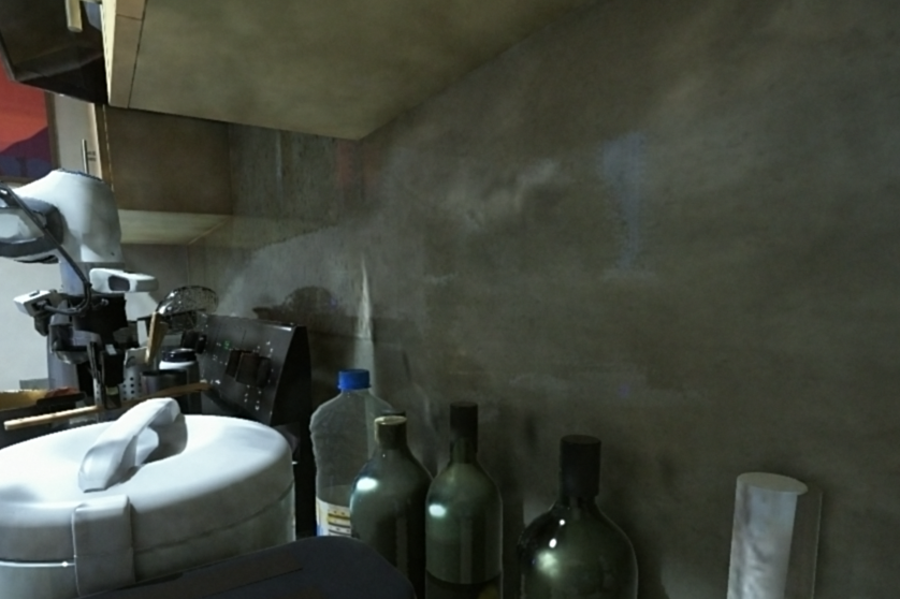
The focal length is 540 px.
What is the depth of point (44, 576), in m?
0.349
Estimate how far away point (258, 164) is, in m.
1.159
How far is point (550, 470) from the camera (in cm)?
46.4
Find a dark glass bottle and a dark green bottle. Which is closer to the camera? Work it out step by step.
Dark glass bottle: at (556, 556), depth ≈ 36.0 cm
Dark green bottle: at (474, 581), depth ≈ 47.8 cm
Compare the depths: 36.0 < 47.8
Closer to the camera: dark glass bottle
